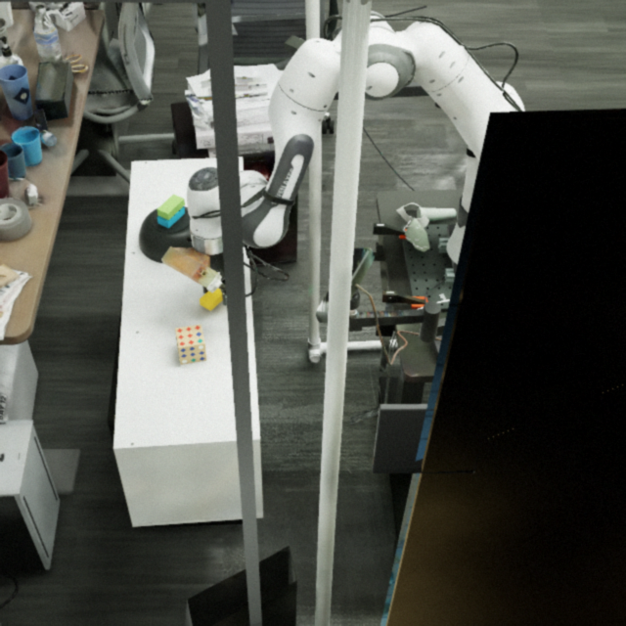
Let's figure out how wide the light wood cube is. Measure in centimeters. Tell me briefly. Probably around 6 cm.
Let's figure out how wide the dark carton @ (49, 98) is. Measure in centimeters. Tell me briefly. Probably around 10 cm.
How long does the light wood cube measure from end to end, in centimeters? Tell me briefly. Estimated 8 cm.
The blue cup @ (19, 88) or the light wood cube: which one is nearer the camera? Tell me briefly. The light wood cube, it seems.
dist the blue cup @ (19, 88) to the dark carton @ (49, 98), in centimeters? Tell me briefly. Close to 9 cm.
